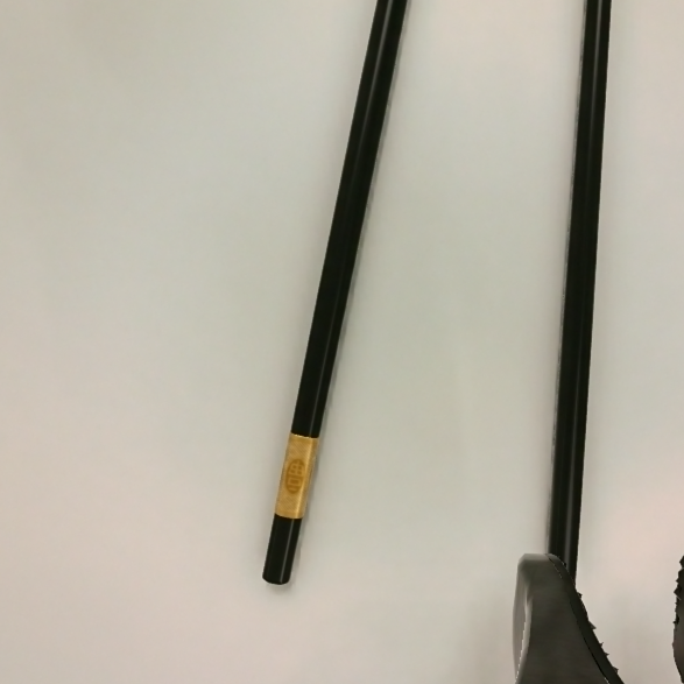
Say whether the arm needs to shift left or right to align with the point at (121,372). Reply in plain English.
I'm going with left.
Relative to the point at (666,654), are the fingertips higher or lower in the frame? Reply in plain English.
The fingertips are higher in the frame.
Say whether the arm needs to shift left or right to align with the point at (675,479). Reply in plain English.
I'm going with right.
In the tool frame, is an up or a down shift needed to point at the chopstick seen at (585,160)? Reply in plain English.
Move up.
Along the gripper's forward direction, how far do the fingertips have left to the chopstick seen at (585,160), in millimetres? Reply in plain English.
41 millimeters forward.
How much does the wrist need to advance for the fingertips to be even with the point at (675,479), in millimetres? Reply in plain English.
Approximately 38 millimeters.
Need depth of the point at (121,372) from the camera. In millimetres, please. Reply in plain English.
Maybe 143 millimeters.
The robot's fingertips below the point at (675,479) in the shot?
Yes.
